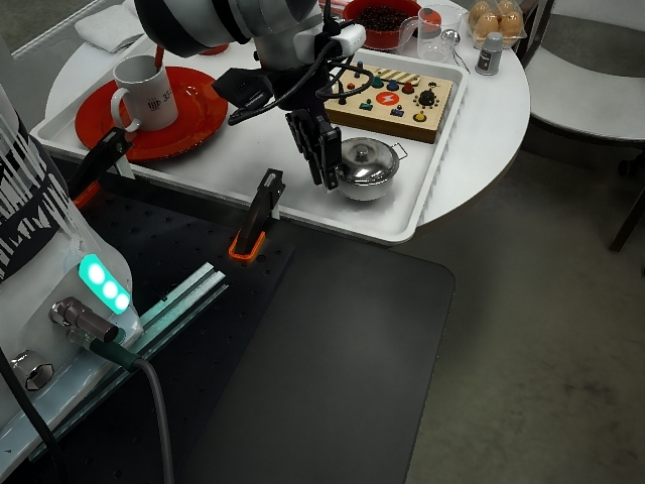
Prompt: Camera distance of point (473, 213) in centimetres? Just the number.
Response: 173.8

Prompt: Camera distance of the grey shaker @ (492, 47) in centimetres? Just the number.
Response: 93.1

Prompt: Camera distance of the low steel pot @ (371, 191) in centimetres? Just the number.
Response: 71.0

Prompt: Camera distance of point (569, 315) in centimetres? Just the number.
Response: 147.8

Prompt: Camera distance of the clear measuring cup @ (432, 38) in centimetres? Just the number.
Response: 94.8

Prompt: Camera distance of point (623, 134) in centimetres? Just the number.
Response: 133.7

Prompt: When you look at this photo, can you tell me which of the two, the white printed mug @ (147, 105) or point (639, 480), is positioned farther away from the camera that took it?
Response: point (639, 480)

